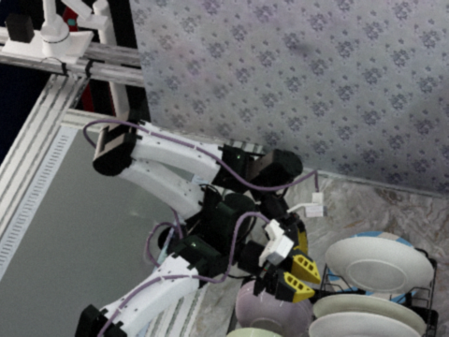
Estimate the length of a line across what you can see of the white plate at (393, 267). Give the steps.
Actual size ≈ 19.6 cm
Edge pixels: (325, 256), (432, 274)
Size in the image = √((432 - 325)² + (274 - 256)²) = 109 px
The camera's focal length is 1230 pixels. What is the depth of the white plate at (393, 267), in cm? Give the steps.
Distance from the camera = focal length · actual size / size in the image = 1230 · 19.6 / 109 = 221.2 cm
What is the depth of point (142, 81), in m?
2.95
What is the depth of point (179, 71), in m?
2.80
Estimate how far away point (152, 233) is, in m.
2.74
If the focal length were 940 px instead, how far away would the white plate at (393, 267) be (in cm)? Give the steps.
Distance from the camera = focal length · actual size / size in the image = 940 · 19.6 / 109 = 169.0 cm
